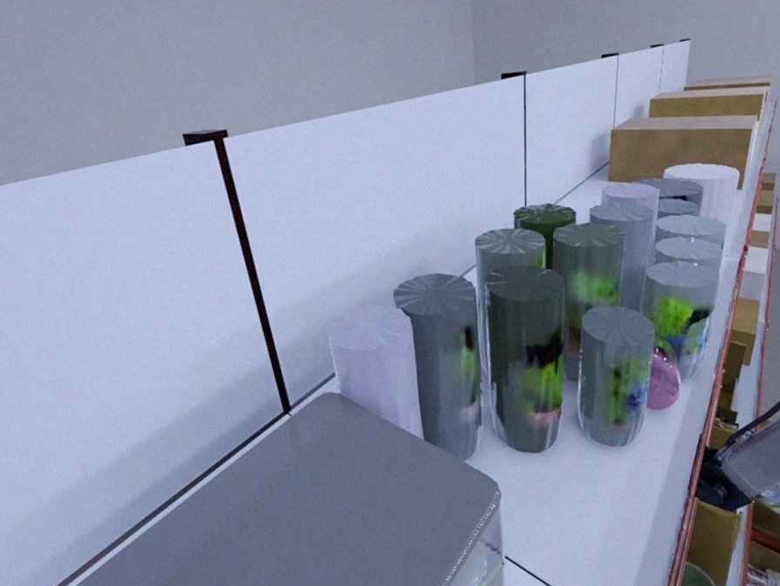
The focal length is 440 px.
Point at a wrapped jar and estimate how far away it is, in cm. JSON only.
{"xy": [604, 339], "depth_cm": 50.9}
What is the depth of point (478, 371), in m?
0.538
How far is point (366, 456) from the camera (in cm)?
38.5
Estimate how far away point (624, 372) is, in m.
0.507
